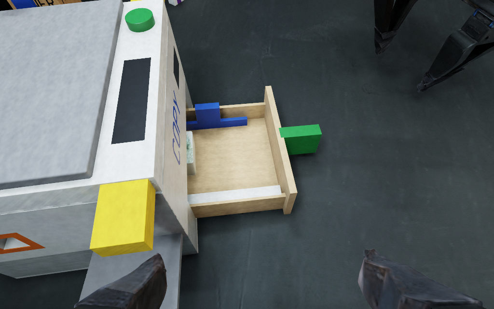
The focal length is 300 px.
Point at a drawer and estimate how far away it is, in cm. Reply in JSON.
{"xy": [251, 140], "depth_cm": 31.5}
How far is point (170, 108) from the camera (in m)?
0.216
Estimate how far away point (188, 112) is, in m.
0.311
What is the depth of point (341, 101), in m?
0.347
